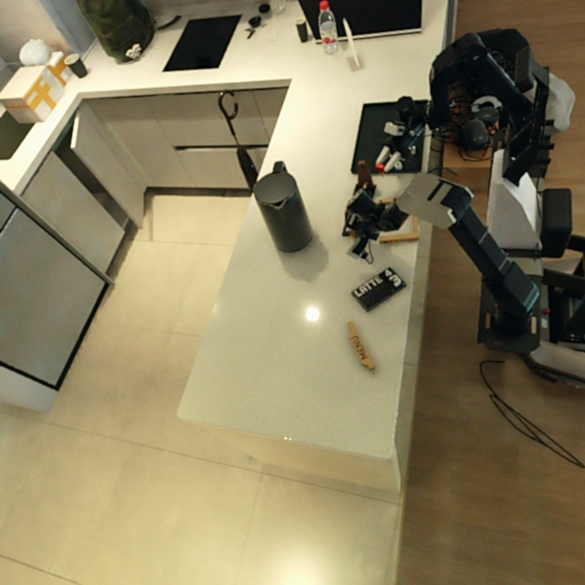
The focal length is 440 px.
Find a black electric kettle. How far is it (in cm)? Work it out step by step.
Location: (283, 188)
Endpoints: (268, 172), (299, 248)
Apparent size = √((299 − 268)² + (248 − 172)²) = 82 px
True size ≈ 25.2 cm
Depth = focal length × true size / apparent size = 440 × 25.2 / 82 = 135.2 cm
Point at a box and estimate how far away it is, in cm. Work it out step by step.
Location: (31, 105)
Endpoints: (14, 117), (50, 71)
Apparent size = √((50 − 14)² + (117 − 71)²) = 58 px
True size ≈ 28.5 cm
Depth = focal length × true size / apparent size = 440 × 28.5 / 58 = 216.2 cm
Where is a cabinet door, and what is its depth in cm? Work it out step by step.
Location: (149, 135)
Endpoints: (118, 96), (181, 186)
Apparent size = √((181 − 118)² + (186 − 96)²) = 110 px
True size ≈ 63.3 cm
Depth = focal length × true size / apparent size = 440 × 63.3 / 110 = 253.2 cm
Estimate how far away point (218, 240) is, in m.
2.619
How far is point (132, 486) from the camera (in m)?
2.003
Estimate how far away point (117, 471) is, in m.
2.056
